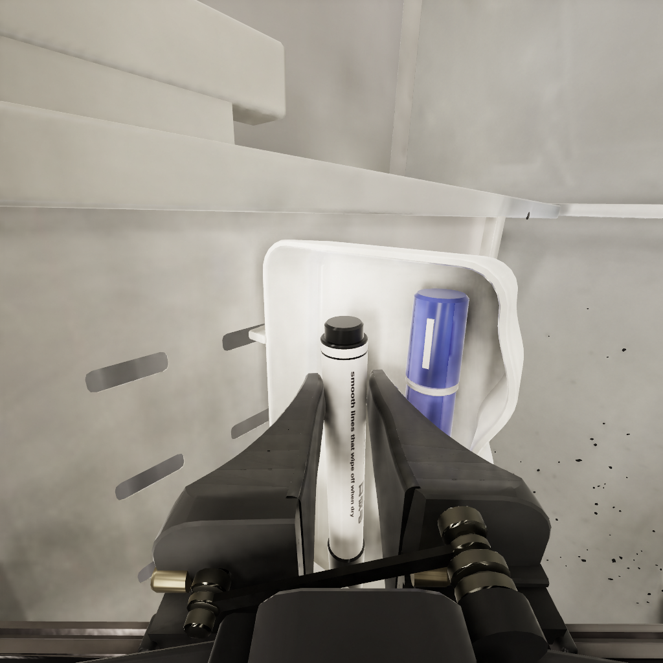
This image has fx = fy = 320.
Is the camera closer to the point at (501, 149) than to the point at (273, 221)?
no

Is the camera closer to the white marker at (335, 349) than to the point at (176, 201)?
no

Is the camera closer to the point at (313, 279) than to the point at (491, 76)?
yes

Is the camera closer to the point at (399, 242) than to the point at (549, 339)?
yes

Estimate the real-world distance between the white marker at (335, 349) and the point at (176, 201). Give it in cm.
6.2cm

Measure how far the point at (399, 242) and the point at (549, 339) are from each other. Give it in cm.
57.2cm

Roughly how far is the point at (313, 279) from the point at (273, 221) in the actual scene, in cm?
2.9cm

